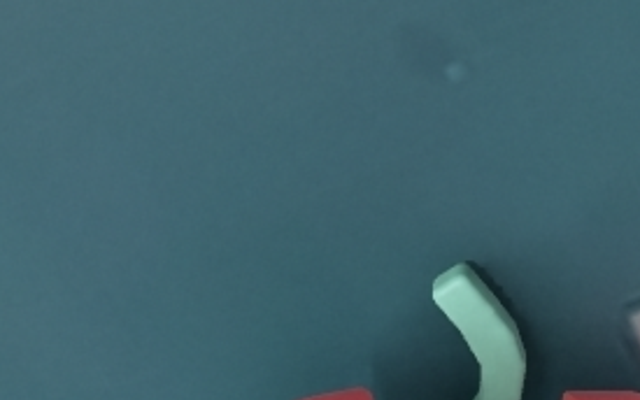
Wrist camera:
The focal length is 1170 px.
In camera coordinates, the spot at pixel column 217, row 387 has a depth of 16 cm.
Depth-wise, of the spot at pixel column 517, row 77 and the spot at pixel column 173, row 338, the nearer is the spot at pixel column 517, row 77.
Between the spot at pixel column 392, row 52 and the spot at pixel column 217, row 387, the distance is 5 cm.
The scene depth at the spot at pixel column 392, row 52 is 14 cm.
The depth of the spot at pixel column 87, row 189 is 15 cm.
Taking depth into account, the spot at pixel column 87, row 189 and the spot at pixel column 173, row 338 are 2 cm apart.
The spot at pixel column 264, row 196 has a depth from the camera of 15 cm.
From the lens, the spot at pixel column 445, row 373 is about 15 cm away.
